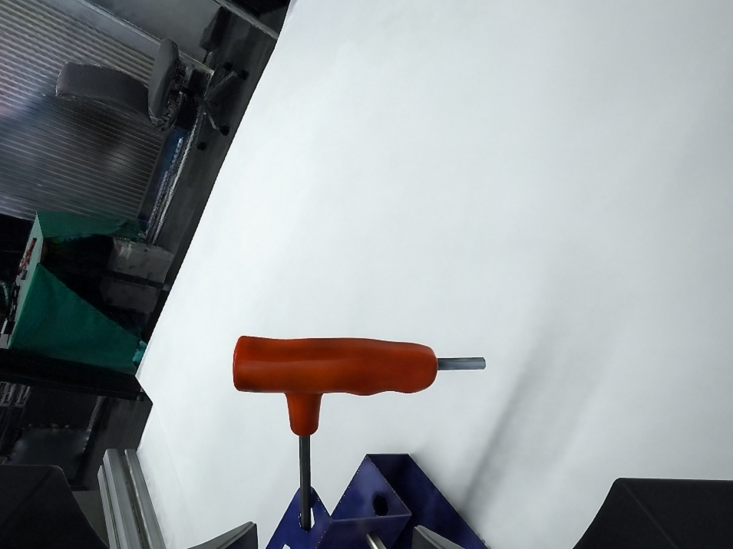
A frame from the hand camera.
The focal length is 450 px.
The in-plane displacement between the gripper axis and pixel x=516, y=215 amounts to 9.5cm to the right and 7.3cm up.
Measured sideways from the fingers, the position of pixel x=703, y=399 is 13.4cm to the right.
In the gripper's forward direction, the gap from the tips to pixel x=369, y=46 measures 32.8cm.
With respect to the gripper tips, the lateral displacement of pixel x=369, y=46 is 2.5cm to the right.
Looking through the camera, pixel x=703, y=399 is about 16.3cm away.
The up/down offset of pixel x=703, y=399 from the tool axis, in the tool frame, is 2.8cm up.
